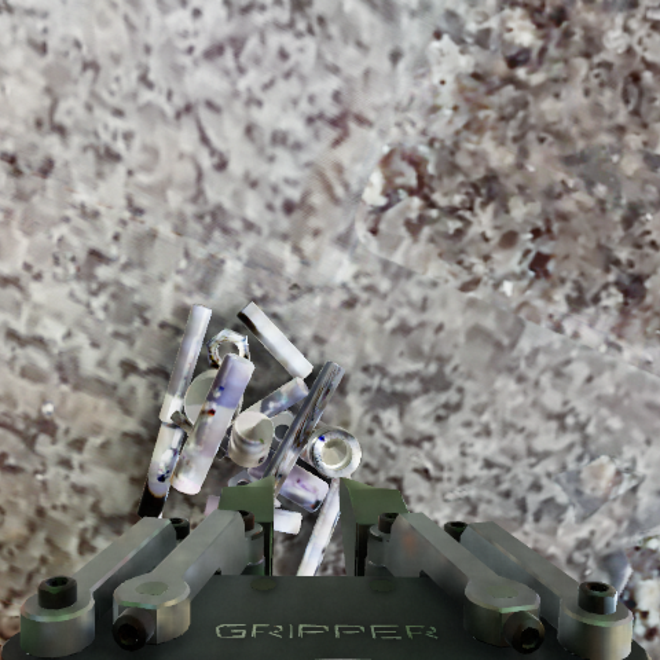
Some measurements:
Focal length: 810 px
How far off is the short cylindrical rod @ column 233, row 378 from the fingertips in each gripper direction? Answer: left 22 mm, then up 27 mm, then forward 18 mm
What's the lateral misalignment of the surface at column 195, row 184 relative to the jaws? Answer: left 34 mm
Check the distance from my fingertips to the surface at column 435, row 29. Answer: 146 mm
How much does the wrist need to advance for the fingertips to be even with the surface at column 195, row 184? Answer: 39 mm
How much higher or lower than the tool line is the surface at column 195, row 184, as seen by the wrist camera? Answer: up 86 mm
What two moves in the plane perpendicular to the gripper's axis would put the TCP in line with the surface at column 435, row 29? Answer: right 42 mm, then up 134 mm
